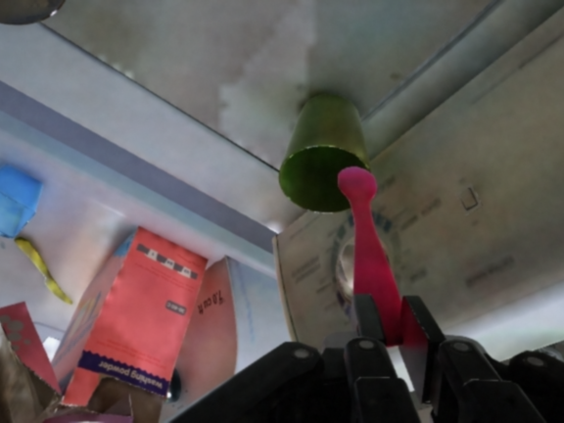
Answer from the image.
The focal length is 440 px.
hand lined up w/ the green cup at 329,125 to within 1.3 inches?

No

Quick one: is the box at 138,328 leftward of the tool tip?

Yes

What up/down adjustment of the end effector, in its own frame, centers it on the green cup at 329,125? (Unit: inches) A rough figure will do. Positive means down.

-3

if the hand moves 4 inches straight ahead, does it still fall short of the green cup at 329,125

Yes

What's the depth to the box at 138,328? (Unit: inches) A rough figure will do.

19

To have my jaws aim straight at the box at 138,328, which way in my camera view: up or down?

down

